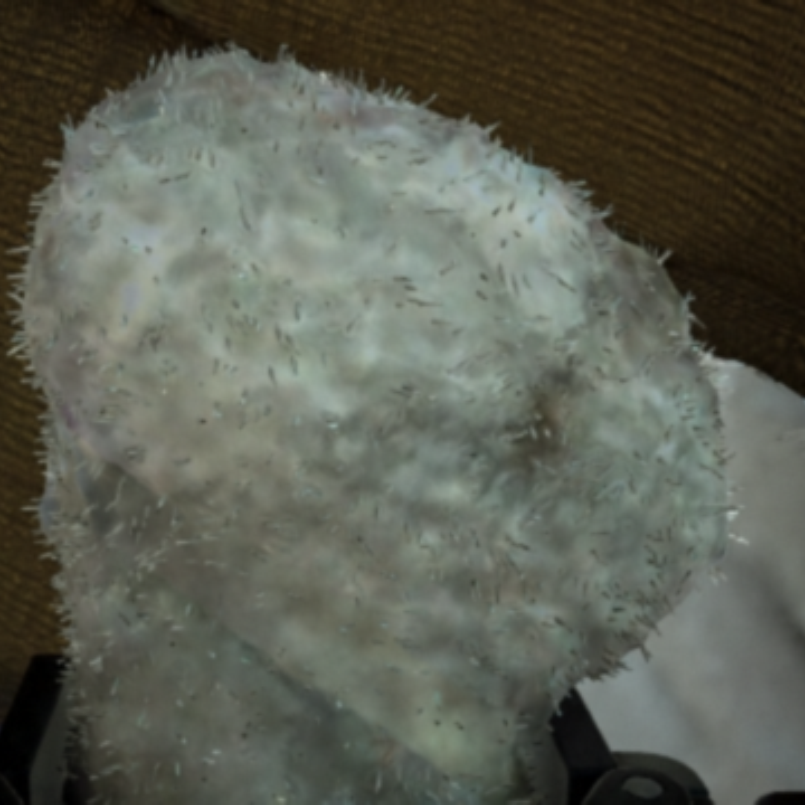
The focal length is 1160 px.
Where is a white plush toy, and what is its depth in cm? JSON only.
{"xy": [403, 334], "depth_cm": 14.5}
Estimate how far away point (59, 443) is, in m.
0.17
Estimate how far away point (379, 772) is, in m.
0.15
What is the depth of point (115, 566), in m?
0.16
